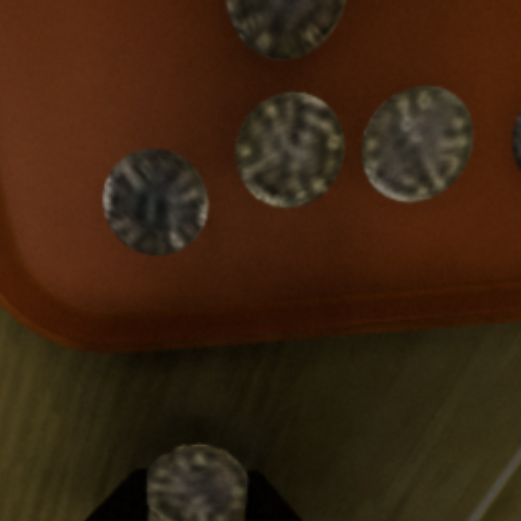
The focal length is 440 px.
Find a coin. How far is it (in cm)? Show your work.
Position in the image: (180, 489)
Endpoints: (147, 487), (247, 487)
Apparent size = 247 − 147 = 100 px
Actual size ≈ 2.4 cm
Distance = focal length × actual size / apparent size = 440 × 2.4 / 100 = 10.6 cm
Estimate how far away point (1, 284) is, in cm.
10.8
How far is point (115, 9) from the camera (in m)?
0.094
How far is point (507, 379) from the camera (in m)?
0.128
